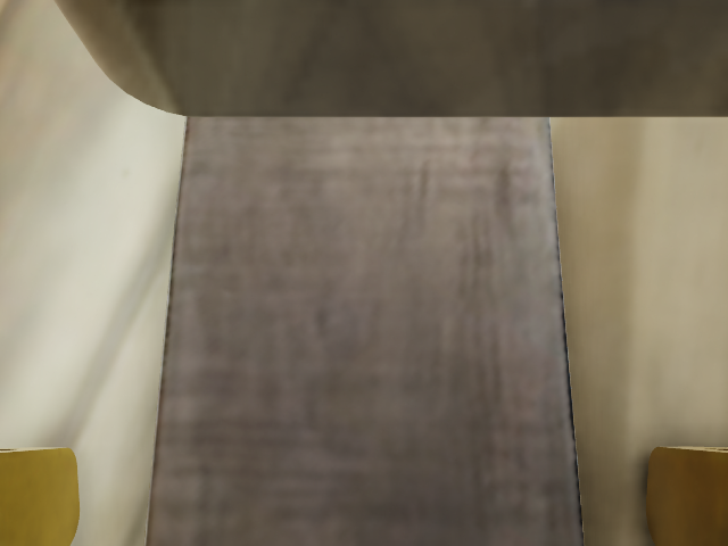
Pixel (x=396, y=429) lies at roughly 103 mm from the camera.
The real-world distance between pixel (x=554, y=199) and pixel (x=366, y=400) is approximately 49 mm.
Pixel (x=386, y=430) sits 103 mm from the camera.
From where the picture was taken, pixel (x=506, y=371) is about 106 mm away.
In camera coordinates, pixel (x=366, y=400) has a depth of 105 mm.
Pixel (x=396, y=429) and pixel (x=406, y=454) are 4 mm apart.
